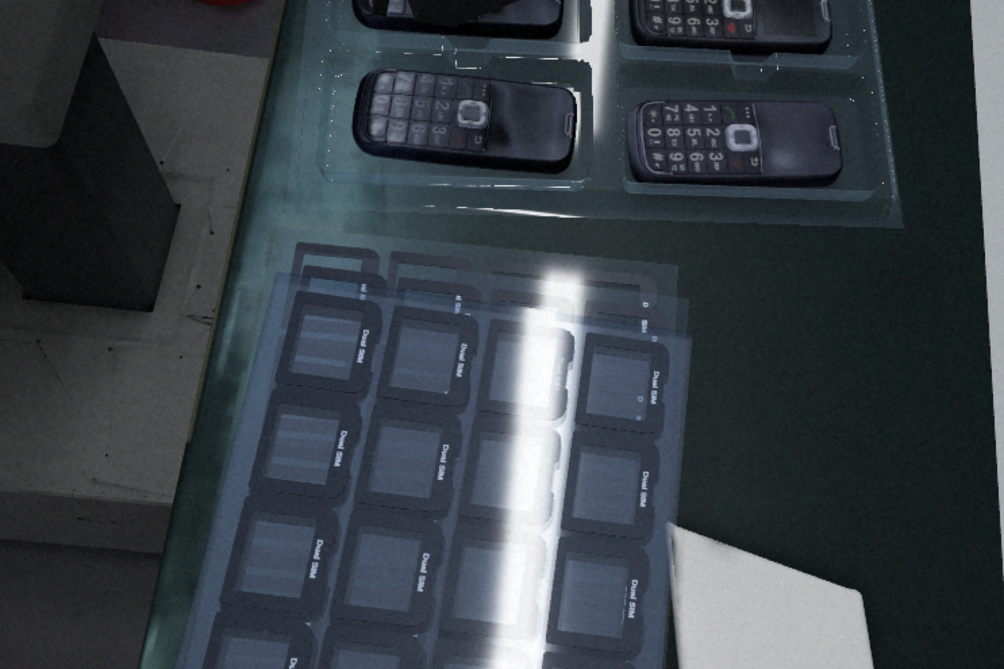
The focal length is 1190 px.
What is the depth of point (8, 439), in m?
1.082
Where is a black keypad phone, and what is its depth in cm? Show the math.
Position in the image: (699, 4)
Opposite edges: (628, 7), (832, 18)
Apparent span = sqrt((832 - 628)**2 + (18 - 7)**2) = 204 px
True span ~ 12.1 cm
Depth = focal length * true span / apparent span = 1190 * 12.1 / 204 = 70.6 cm
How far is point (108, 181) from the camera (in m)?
1.007
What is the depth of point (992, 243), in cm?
68.0
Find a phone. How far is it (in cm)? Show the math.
Position in the image: (506, 129)
Opposite edges: (354, 109), (575, 132)
Apparent span = sqrt((575 - 354)**2 + (132 - 109)**2) = 222 px
True span ~ 12.0 cm
Depth = focal length * true span / apparent span = 1190 * 12.0 / 222 = 64.3 cm
